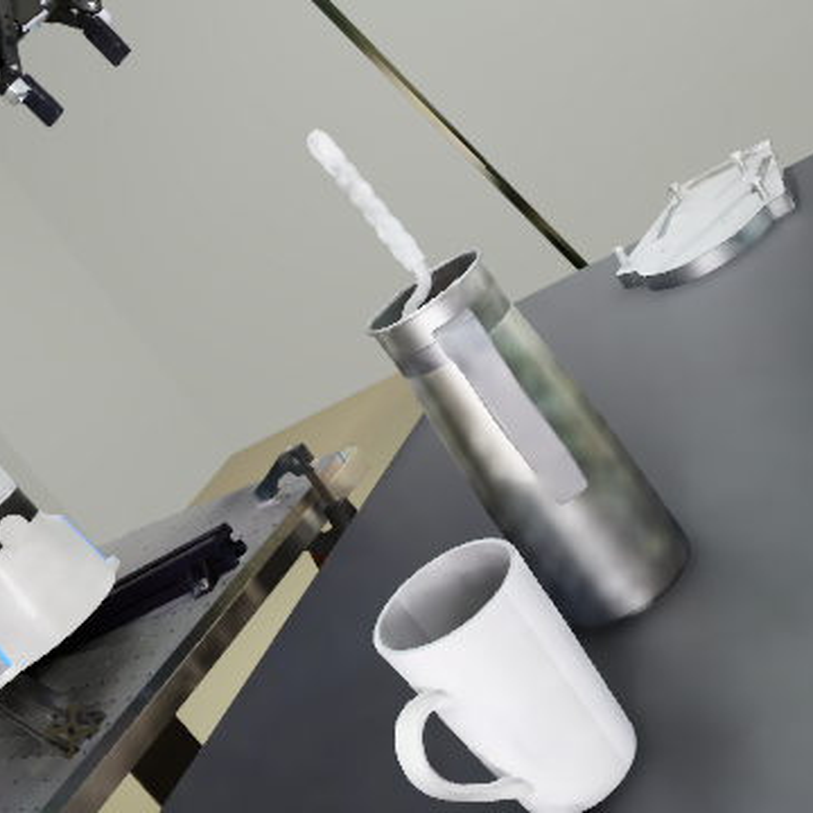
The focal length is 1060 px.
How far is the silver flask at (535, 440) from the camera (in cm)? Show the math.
Real size ≈ 8.9 cm
Endpoints: (470, 487), (591, 401)
Apparent size = sqrt((591 - 470)^2 + (487 - 401)^2) = 148 px
Distance = focal length * real size / apparent size = 1060 * 8.9 / 148 = 63.7 cm
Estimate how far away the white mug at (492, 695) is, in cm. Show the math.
Real size ≈ 10.8 cm
Endpoints: (397, 757), (577, 641)
Apparent size = sqrt((577 - 397)^2 + (757 - 641)^2) = 214 px
Distance = focal length * real size / apparent size = 1060 * 10.8 / 214 = 53.5 cm
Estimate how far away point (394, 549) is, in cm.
96.1
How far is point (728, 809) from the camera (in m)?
0.475
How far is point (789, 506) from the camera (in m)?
0.636
